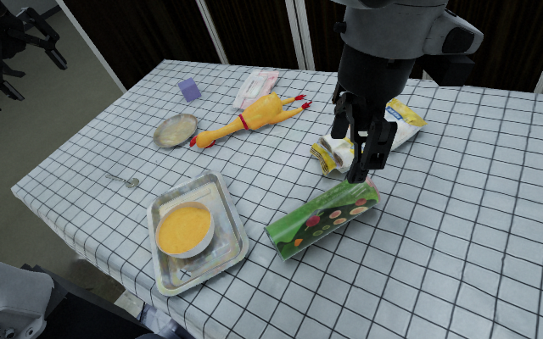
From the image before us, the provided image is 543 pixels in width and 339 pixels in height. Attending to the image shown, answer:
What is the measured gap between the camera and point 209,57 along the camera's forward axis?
1.491m

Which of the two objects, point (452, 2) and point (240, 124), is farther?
point (452, 2)

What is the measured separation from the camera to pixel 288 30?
108.4 cm

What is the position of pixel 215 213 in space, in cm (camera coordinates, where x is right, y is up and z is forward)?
(-11.7, -9.4, 64.9)

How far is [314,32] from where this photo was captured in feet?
3.574

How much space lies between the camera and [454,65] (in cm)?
29.5

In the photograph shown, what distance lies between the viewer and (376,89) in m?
0.315

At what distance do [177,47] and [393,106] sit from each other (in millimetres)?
1073

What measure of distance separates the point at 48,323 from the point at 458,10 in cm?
141.8

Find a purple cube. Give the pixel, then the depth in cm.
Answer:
[193,93], 95.1 cm

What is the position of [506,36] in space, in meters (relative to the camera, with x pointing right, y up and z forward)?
(0.666, 0.376, 0.869)

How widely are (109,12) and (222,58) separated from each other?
0.515 metres

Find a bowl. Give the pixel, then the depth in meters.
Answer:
(208,237), 0.561 meters

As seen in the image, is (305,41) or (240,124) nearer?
(240,124)

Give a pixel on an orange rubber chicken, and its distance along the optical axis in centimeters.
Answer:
(254, 119), 77.0 centimeters

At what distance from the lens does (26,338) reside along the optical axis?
55.7 cm

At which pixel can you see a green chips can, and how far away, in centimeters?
(286, 234), 50.7 centimeters

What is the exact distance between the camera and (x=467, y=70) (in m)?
0.300

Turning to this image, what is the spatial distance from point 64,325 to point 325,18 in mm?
1126

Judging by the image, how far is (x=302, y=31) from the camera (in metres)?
1.073

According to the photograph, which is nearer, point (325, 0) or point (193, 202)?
point (193, 202)
